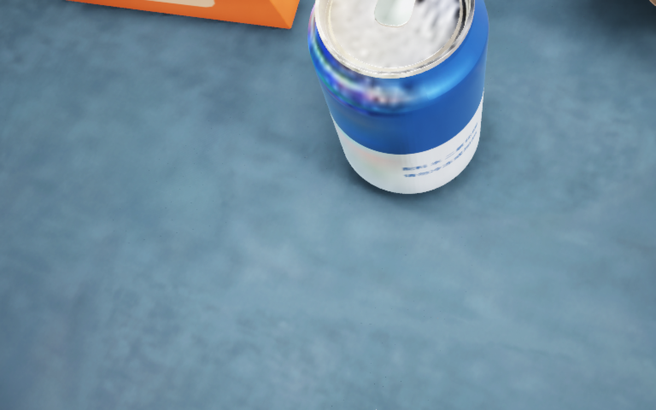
Depth of the spot at pixel x=202, y=120 minus depth of the spot at pixel x=426, y=125 (centimeters)? Tell me briefly.
Answer: 10.6 cm.
What's the range from the camera to the spot at pixel x=294, y=330 (centimeters)? Answer in a sentence.
Answer: The spot at pixel x=294, y=330 sits about 33.6 cm away.
Depth of the spot at pixel x=15, y=219 from the viewer (centimeters)? Tell me briefly.
Answer: Around 37.6 cm.
How far from the camera would you say the spot at pixel x=435, y=252 is (centimeters)? Answer in a sentence.
Answer: The camera is 33.8 cm from the spot at pixel x=435, y=252.
which one is more distant the spot at pixel x=480, y=280 or the spot at pixel x=414, y=10
Tell me briefly.
Answer: The spot at pixel x=480, y=280, I'd say.
